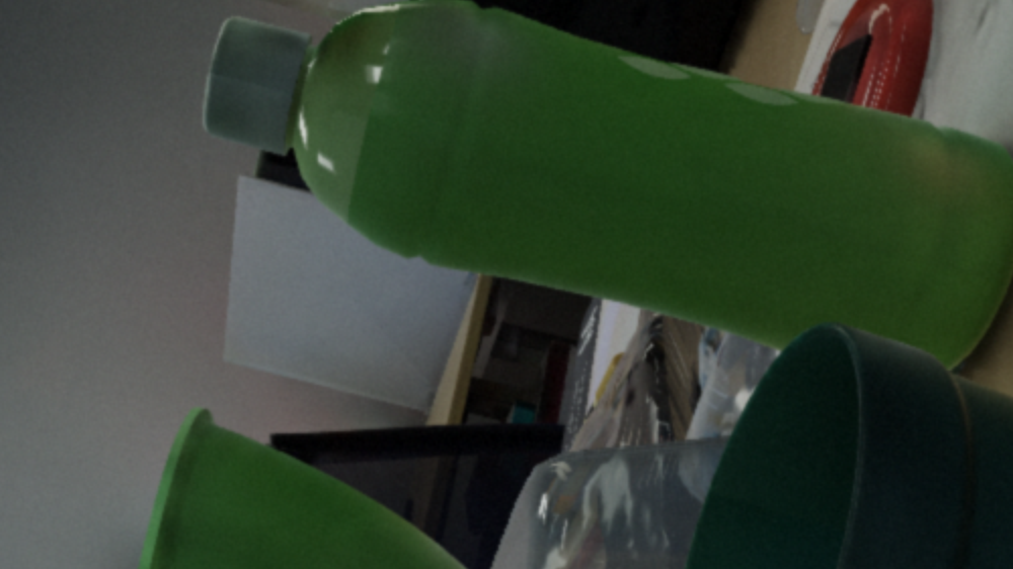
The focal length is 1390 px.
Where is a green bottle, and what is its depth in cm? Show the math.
Location: (614, 171)
Opposite edges: (209, 69), (1010, 280)
Size in the image = sqrt((1010 - 209)^2 + (280 - 69)^2) = 828 px
True size: about 20.7 cm
Distance from the camera = focal length * true size / size in the image = 1390 * 20.7 / 828 = 34.8 cm
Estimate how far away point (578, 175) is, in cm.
34.2
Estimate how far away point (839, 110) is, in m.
0.354
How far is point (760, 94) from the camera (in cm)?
35.2
